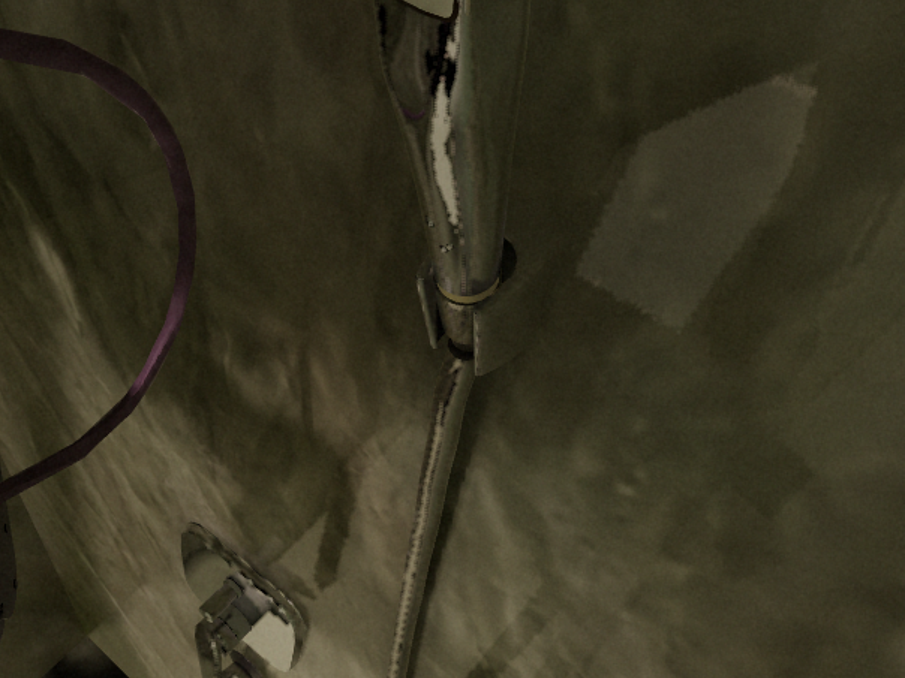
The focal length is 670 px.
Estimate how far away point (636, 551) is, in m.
0.30
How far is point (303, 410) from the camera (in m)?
0.41
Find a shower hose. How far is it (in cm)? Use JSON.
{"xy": [430, 509], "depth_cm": 34.7}
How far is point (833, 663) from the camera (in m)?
0.27
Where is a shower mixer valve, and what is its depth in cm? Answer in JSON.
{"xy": [209, 566], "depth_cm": 67.5}
